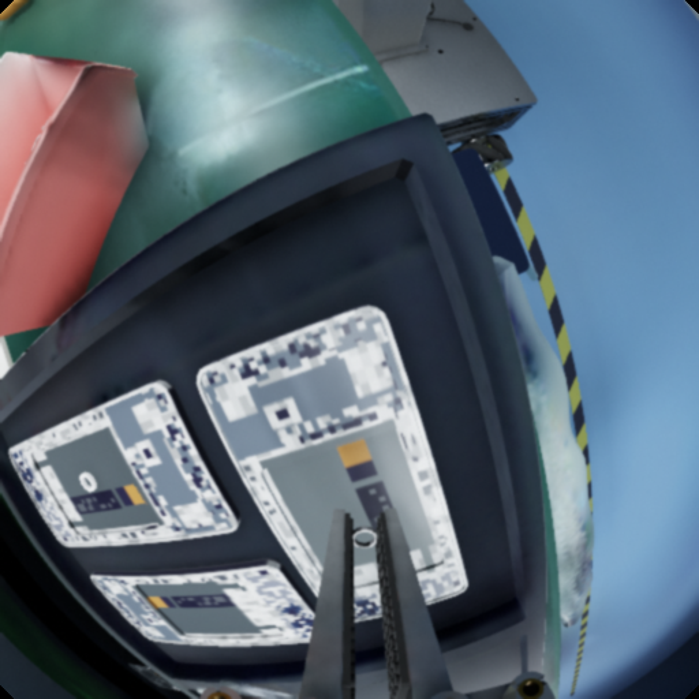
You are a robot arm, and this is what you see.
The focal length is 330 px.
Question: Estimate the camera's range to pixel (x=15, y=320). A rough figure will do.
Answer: The depth is 0.10 metres.

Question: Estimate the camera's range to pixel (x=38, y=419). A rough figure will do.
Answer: The depth is 0.13 metres.

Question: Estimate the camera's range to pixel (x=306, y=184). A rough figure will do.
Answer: The depth is 0.10 metres.

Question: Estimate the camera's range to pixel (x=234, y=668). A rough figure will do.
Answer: The depth is 0.17 metres.

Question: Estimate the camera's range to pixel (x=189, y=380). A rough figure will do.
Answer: The depth is 0.13 metres.

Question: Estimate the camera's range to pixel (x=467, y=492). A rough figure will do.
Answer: The depth is 0.14 metres.

